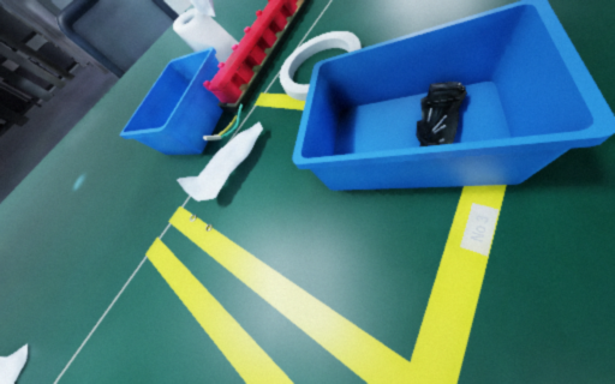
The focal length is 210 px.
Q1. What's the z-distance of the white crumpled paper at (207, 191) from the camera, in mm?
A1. about 204 millimeters

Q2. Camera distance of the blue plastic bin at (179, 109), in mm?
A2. about 237 millimeters

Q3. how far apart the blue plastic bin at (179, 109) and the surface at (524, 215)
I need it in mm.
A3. about 311 millimeters

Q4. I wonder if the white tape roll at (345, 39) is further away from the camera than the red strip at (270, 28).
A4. no

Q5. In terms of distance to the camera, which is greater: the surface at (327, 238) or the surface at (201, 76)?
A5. the surface at (201, 76)

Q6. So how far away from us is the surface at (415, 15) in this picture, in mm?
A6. about 235 millimeters

